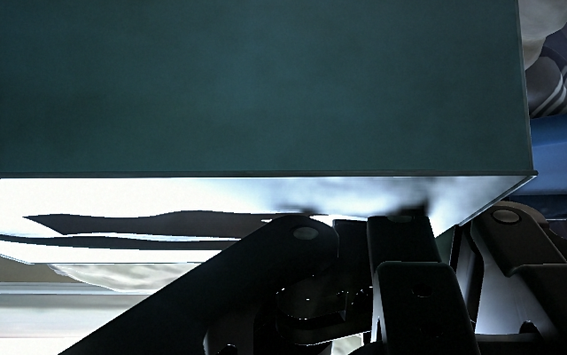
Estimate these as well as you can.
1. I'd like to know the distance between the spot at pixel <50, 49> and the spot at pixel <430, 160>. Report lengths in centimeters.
5.7 centimeters or so.
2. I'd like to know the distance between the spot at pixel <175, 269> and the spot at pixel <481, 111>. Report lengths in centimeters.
90.2 centimeters or so.
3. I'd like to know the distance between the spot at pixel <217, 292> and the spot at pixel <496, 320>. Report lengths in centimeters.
4.8 centimeters or so.
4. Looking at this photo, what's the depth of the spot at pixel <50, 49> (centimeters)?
Its depth is about 10.0 centimeters.
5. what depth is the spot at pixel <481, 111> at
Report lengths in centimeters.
Roughly 9.7 centimeters.
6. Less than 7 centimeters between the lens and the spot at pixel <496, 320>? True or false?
false
